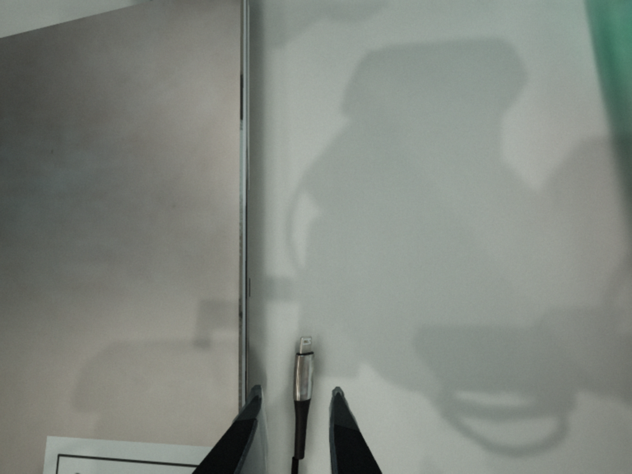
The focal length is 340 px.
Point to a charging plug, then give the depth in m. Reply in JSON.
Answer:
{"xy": [303, 364], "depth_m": 0.150}

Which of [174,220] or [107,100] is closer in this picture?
[174,220]

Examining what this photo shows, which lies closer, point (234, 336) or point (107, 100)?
point (234, 336)

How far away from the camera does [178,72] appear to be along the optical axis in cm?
17.9

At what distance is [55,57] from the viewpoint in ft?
0.656

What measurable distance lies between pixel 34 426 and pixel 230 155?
156 millimetres

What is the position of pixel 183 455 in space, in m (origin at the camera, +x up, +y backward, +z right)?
(-0.091, -0.142, -0.055)

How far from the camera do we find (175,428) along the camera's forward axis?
14.5 centimetres

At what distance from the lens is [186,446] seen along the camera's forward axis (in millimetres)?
143

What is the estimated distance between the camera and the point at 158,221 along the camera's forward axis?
0.542ft

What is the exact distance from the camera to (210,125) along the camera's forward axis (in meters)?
0.169

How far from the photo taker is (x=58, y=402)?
0.523 ft

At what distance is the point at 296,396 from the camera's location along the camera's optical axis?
14.8 cm

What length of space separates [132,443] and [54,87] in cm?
19.3

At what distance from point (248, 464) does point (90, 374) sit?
0.391 ft

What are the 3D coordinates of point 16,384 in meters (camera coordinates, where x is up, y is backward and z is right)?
(-0.071, -0.166, -0.145)

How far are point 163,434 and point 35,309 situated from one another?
0.092 meters

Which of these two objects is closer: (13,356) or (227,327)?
(227,327)
